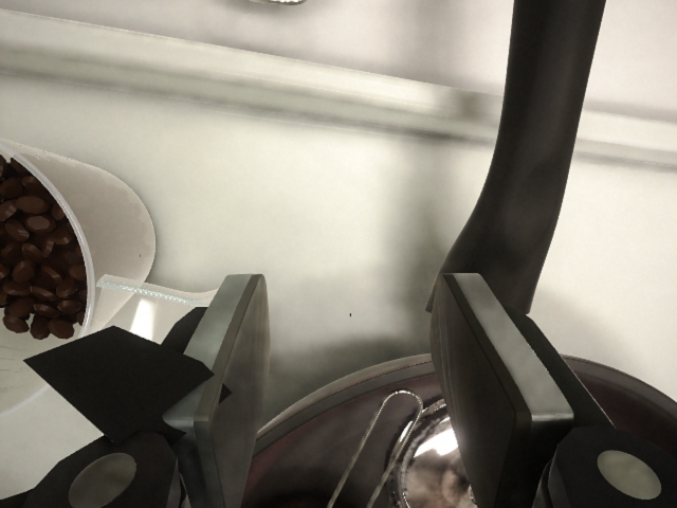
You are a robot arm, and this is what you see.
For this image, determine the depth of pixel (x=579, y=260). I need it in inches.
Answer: 8.7 in
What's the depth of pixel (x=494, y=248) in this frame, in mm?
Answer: 141 mm
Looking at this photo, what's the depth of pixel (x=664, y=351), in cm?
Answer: 23.7 cm
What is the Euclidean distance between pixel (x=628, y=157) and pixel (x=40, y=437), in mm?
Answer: 321 mm
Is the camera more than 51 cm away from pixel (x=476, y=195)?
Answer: Nope
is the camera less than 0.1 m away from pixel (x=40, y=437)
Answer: Nope
